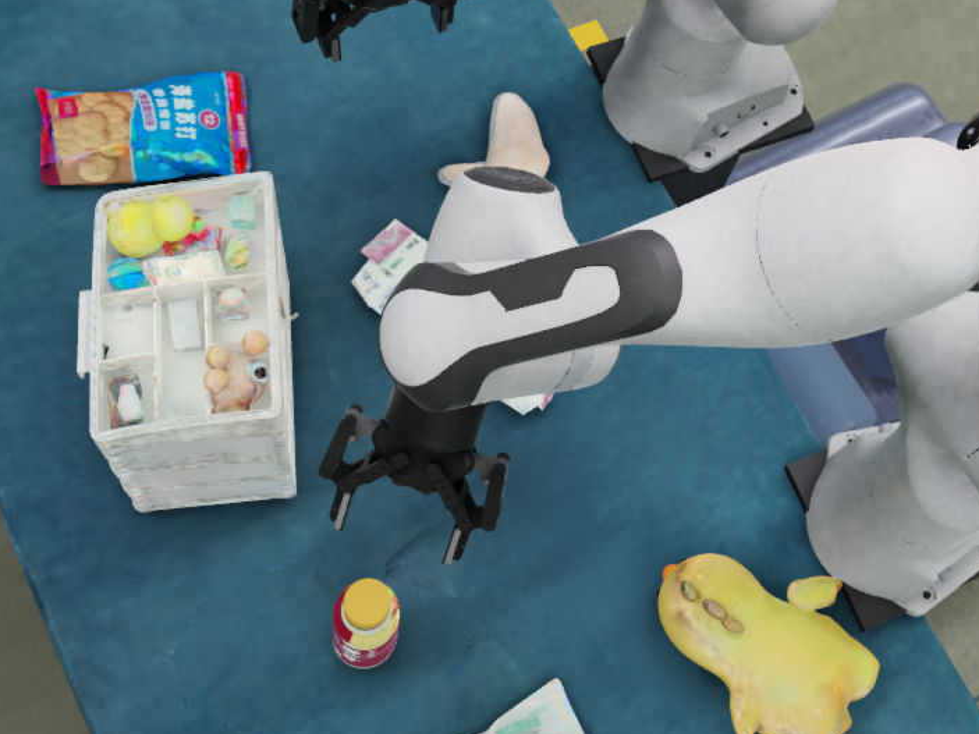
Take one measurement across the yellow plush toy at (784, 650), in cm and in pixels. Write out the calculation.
Actual span ≈ 18.5 cm
Edge pixels: (716, 554), (842, 733)
Span in pixels = √((842 - 716)² + (733 - 554)²) = 219 px
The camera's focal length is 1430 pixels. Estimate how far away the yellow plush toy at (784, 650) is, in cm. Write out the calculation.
Distance = focal length · actual span / span in pixels = 1430 · 18.5 / 219 = 120.8 cm
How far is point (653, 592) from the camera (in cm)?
133.0
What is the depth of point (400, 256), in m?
1.40
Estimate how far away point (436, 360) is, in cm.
92.4
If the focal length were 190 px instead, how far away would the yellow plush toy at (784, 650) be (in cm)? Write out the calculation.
Distance = focal length · actual span / span in pixels = 190 · 18.5 / 219 = 16.1 cm
